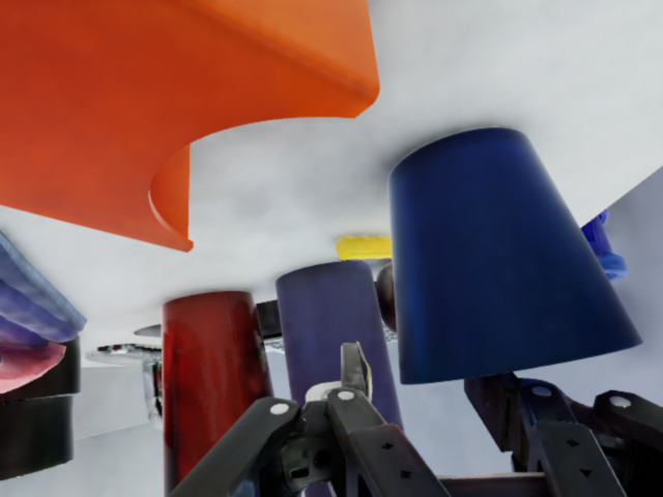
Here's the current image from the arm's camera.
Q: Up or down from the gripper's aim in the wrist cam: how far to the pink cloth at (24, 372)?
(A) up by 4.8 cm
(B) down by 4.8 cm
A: (B) down by 4.8 cm
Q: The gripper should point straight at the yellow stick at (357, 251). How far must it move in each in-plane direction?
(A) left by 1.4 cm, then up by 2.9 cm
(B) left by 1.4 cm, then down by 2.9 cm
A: (A) left by 1.4 cm, then up by 2.9 cm
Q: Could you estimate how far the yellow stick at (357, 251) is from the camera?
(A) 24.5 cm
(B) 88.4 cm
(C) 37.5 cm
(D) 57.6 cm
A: (A) 24.5 cm
